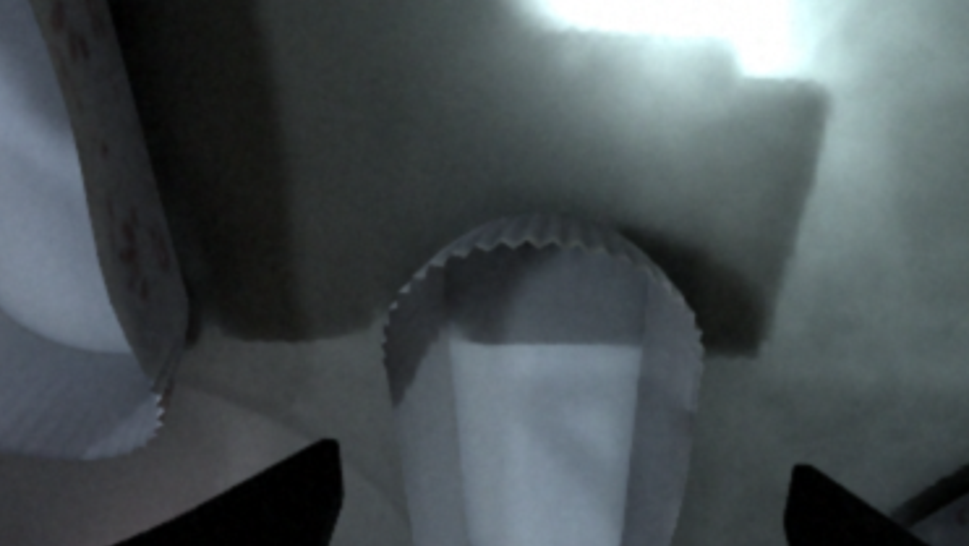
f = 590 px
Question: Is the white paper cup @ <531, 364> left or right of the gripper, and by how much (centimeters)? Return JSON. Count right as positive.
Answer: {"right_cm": -1.0}

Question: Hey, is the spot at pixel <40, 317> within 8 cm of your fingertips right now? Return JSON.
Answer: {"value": false}

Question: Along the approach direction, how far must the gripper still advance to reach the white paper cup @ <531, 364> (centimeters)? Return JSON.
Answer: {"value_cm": 4.2}

